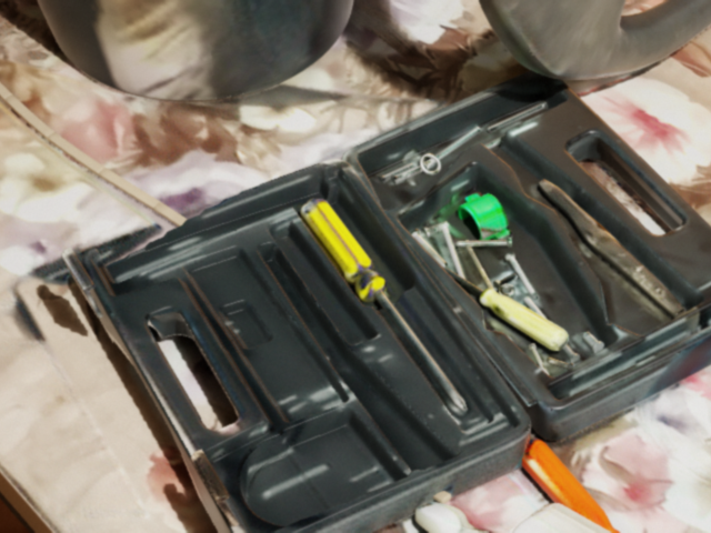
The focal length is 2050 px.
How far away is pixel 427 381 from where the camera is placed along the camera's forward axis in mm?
1086

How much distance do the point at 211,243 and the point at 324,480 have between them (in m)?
0.170

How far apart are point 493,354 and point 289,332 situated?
114 millimetres

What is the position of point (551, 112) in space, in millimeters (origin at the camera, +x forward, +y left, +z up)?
(1212, -116, 91)

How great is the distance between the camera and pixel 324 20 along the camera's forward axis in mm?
1275

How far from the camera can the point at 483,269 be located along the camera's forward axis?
1.153m

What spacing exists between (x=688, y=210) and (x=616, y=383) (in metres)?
0.133

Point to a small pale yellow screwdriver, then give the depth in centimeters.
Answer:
[554, 340], 109.9 centimeters

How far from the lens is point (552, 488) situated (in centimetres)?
104.9

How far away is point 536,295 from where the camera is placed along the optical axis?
3.728 ft

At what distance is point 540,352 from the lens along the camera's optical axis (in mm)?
1111

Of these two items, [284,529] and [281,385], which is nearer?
[284,529]

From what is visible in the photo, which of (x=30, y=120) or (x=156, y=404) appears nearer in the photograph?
(x=156, y=404)

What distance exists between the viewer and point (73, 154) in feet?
4.105

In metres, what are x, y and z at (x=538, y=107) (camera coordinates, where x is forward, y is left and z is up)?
(1.236, -0.111, 0.096)

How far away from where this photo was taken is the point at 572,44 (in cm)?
115.9

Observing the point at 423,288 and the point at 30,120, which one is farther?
the point at 30,120

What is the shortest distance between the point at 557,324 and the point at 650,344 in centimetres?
5.5
